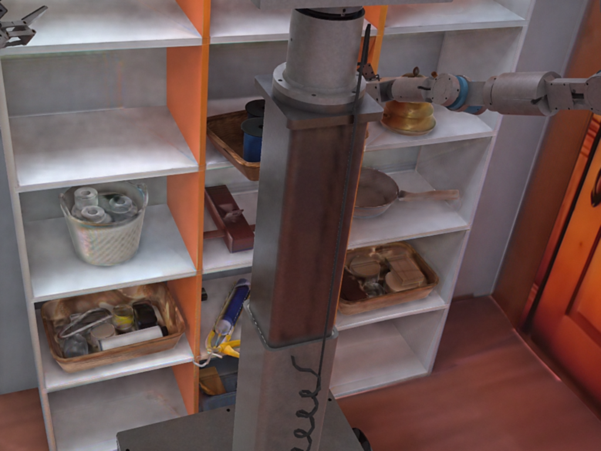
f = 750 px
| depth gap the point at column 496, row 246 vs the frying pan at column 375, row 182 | 50 cm. |
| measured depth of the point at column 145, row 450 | 175 cm. |
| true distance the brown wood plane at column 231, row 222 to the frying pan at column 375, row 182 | 51 cm. |
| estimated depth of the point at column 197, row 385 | 208 cm. |
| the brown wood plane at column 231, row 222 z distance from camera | 194 cm. |
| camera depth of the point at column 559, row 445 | 230 cm. |
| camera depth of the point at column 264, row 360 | 129 cm. |
